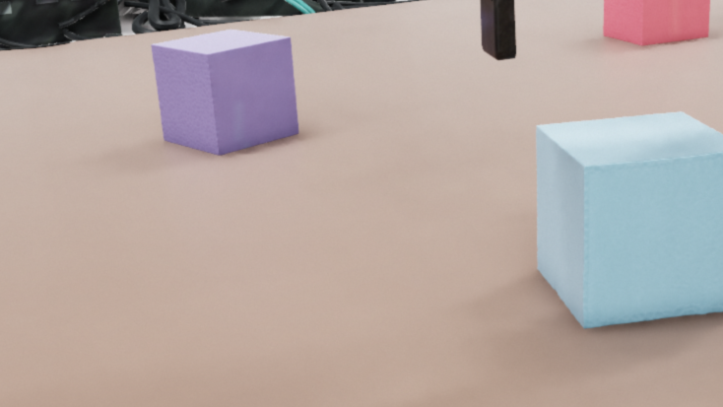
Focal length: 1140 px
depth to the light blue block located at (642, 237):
0.39 m.
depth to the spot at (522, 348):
0.39 m.
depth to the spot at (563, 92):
0.76 m.
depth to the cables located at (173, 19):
1.16 m.
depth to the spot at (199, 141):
0.67 m.
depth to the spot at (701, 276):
0.40 m.
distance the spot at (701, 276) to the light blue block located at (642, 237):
0.03 m.
